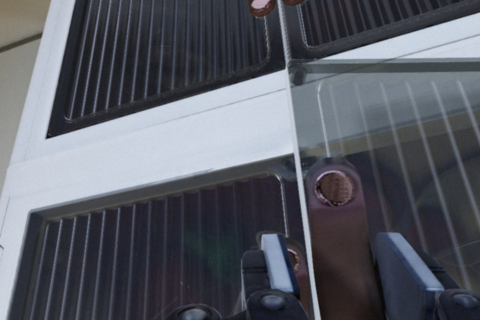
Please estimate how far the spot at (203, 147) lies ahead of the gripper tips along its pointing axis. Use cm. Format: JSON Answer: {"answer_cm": 16.0}
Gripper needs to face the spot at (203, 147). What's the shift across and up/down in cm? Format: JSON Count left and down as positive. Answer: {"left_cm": 4.2, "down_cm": -0.1}
